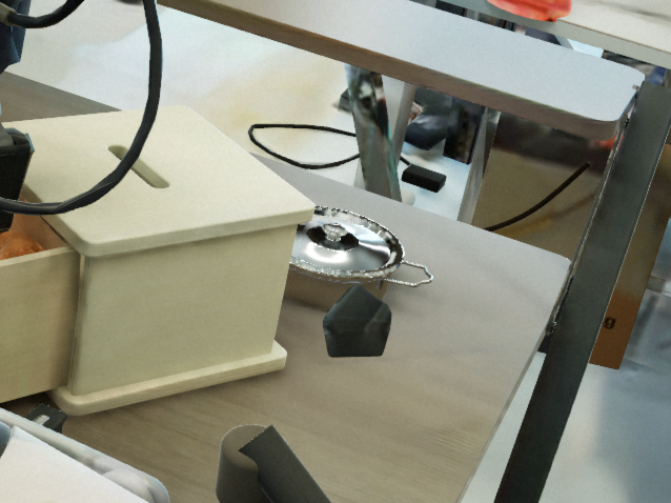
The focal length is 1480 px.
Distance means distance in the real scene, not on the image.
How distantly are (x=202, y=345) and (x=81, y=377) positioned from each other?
7.8cm

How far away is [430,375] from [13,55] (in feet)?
1.123

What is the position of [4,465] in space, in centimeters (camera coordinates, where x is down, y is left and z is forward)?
(6.7, 10.3, 46.0)

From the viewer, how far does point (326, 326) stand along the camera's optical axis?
0.470 meters

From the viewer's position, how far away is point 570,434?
2225 mm

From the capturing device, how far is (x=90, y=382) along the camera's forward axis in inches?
32.12

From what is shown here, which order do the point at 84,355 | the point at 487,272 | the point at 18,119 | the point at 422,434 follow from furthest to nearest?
the point at 18,119, the point at 487,272, the point at 422,434, the point at 84,355

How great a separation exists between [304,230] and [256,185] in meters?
0.145

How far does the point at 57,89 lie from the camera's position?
121.7cm

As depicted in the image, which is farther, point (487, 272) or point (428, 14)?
point (428, 14)

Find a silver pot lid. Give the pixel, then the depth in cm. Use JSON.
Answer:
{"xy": [347, 236], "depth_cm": 100.6}

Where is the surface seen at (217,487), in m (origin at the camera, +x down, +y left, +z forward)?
(0.076, 0.038, 0.474)

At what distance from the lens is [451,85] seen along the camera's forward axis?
106.9 centimetres

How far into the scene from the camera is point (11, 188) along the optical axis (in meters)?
0.731

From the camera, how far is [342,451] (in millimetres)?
836

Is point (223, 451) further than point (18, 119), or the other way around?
point (18, 119)

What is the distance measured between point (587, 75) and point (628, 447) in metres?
1.200

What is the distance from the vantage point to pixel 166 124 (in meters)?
0.913
